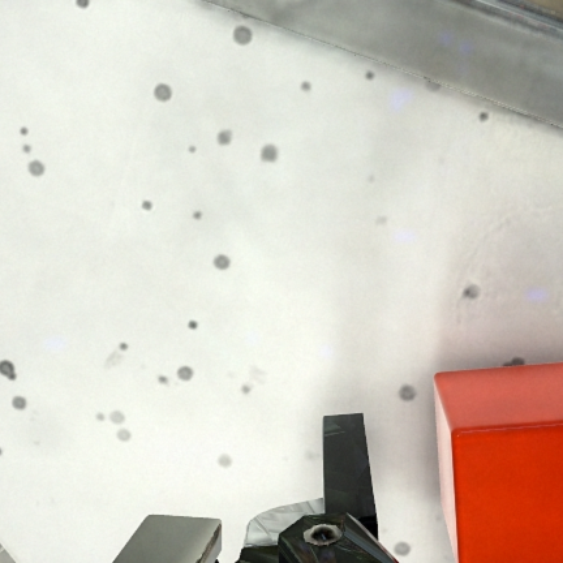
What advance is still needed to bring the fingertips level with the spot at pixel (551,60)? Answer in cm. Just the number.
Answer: 1.3
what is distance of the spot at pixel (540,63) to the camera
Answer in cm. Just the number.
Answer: 16.1
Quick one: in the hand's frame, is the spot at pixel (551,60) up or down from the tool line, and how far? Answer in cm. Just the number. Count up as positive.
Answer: 6.7
